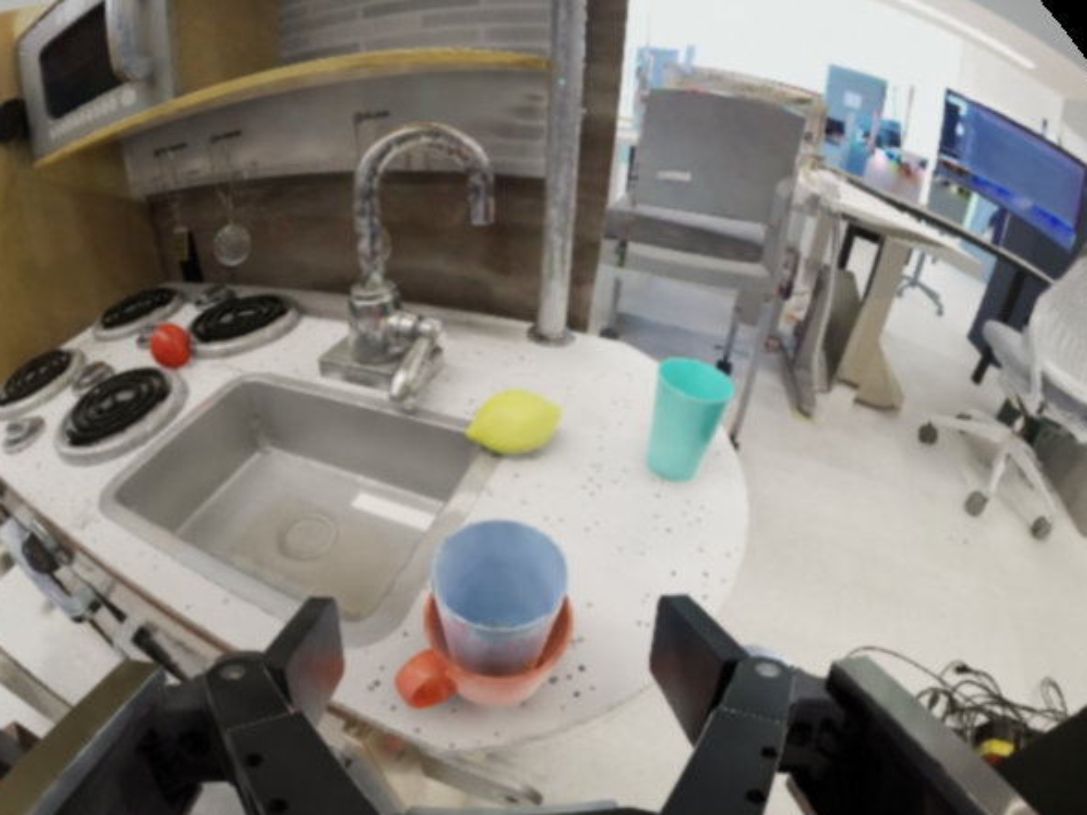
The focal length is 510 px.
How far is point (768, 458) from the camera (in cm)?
122.0
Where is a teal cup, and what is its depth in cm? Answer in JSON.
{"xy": [676, 432], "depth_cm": 28.3}
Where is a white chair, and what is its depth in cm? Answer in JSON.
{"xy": [1043, 380], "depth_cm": 78.6}
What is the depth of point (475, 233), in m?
0.435
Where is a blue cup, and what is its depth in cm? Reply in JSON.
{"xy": [504, 602], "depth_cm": 22.2}
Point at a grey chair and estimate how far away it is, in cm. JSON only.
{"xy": [685, 201], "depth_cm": 82.7}
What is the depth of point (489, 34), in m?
0.285
